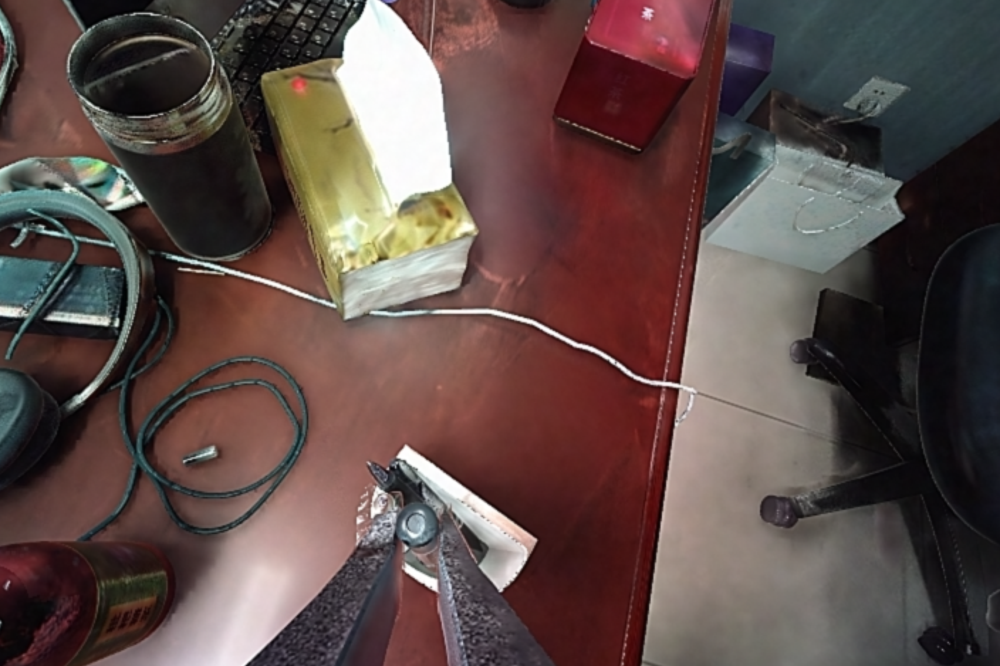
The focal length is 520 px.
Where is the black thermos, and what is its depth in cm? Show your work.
Pixel: (192, 152)
Endpoints: (125, 171), (235, 97)
Size in the image = √((235 - 125)² + (171 - 97)²) = 133 px
Real size ≈ 8.1 cm
Distance from the camera = focal length · real size / size in the image = 520 · 8.1 / 133 = 31.7 cm
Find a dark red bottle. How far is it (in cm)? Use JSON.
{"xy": [39, 609], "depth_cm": 20.6}
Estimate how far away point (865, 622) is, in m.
1.058
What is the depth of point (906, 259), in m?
1.234
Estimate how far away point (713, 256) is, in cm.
133.5
